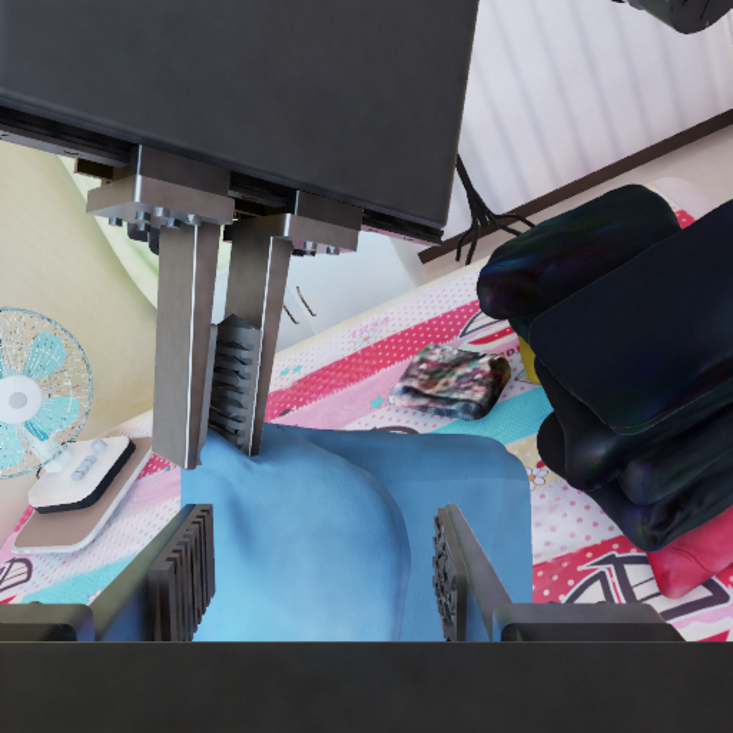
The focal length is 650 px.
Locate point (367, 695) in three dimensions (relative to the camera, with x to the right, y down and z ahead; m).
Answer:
(0.000, 0.038, 0.076)

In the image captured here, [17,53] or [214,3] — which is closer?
[17,53]

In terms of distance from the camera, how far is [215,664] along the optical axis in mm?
82

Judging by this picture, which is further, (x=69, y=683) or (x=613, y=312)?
(x=613, y=312)

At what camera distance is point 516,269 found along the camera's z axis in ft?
2.91

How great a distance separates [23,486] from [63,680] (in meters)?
1.64

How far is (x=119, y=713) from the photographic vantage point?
0.07 metres

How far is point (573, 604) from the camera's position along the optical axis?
0.10m

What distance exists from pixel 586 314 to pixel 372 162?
58.8 cm

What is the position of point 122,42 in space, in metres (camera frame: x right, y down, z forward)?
(-0.053, -0.070, 0.140)

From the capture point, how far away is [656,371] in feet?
1.97

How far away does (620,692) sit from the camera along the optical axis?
0.08 metres

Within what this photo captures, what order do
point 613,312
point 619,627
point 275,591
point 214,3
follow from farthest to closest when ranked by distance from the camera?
point 613,312
point 275,591
point 214,3
point 619,627

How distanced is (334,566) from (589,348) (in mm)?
570

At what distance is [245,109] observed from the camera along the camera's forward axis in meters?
0.16

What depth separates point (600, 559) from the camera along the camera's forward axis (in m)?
0.68

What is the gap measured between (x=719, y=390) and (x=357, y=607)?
536mm
